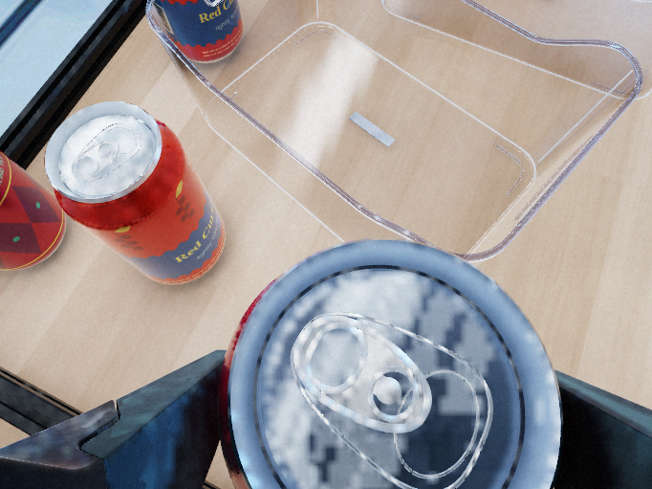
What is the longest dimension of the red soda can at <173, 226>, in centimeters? 11.8 cm
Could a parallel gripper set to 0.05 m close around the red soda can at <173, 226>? Nope
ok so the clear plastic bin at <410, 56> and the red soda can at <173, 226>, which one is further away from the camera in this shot The clear plastic bin
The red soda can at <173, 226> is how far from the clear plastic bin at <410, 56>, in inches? 9.2 in
